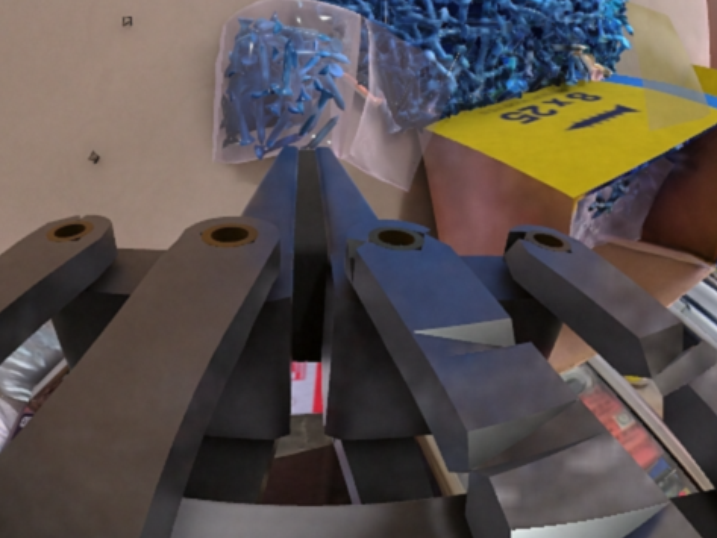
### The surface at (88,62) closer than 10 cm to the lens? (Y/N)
N

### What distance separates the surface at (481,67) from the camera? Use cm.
17.4

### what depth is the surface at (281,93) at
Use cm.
13.8

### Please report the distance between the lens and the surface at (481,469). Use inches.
0.8

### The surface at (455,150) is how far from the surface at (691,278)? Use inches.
6.4

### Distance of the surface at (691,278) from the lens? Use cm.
17.4

